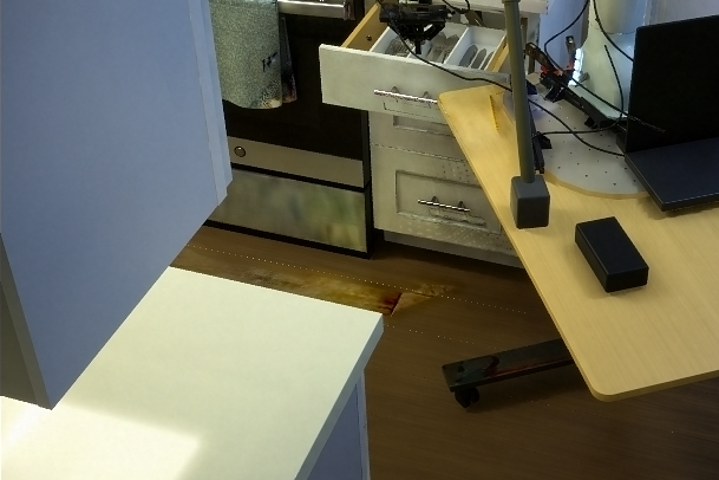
The physical width of the power brick at (616,248) comes out to 0.3ft.
The z-distance from the camera to the power brick at (616,248) is 6.0ft.
